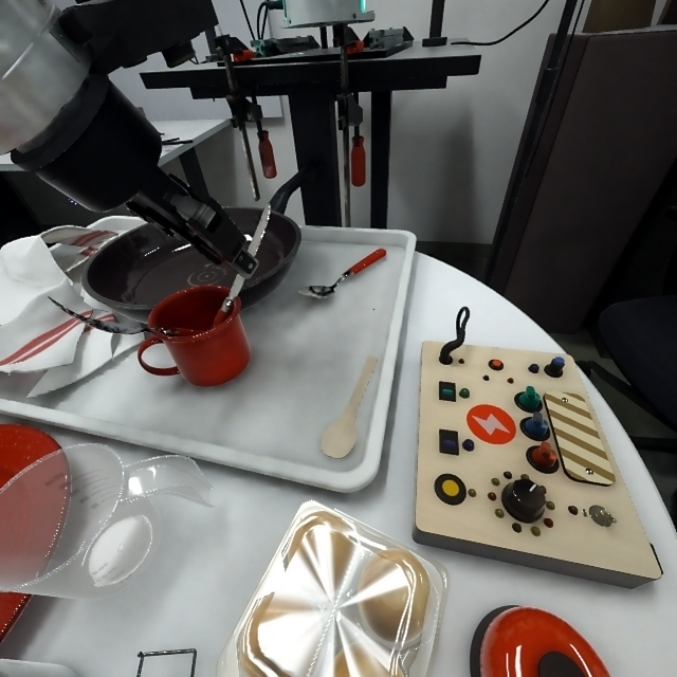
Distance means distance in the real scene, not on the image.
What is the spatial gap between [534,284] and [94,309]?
140.2 centimetres

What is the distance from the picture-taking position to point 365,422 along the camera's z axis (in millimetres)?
320

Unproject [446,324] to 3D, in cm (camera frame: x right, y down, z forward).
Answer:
(14.0, -1.8, 42.6)

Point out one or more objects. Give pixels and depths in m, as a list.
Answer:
- red handled utensil (380, 252): 0.542 m
- clear measuring cup (46, 513): 0.233 m
- red mug (220, 364): 0.344 m
- wooden busy board (505, 439): 0.274 m
- fork (99, 325): 0.274 m

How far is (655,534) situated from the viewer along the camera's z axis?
24.2cm

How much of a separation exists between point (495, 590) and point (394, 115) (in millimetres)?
1806

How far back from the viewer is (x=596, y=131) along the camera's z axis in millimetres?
947

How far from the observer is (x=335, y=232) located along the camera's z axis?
585 millimetres

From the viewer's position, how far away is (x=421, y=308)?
454 millimetres

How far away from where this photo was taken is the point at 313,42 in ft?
2.622

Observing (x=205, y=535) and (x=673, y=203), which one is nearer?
(x=205, y=535)

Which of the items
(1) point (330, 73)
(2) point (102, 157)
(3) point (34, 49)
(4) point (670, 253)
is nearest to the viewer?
(3) point (34, 49)

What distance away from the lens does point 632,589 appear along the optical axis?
220mm

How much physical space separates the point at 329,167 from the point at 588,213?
93.6 centimetres

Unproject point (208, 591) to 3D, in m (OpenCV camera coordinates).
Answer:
(-0.092, 0.179, 0.233)

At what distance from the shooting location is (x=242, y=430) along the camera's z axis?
0.322 meters

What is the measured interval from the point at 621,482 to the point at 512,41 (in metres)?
1.724

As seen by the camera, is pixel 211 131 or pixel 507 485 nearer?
pixel 507 485
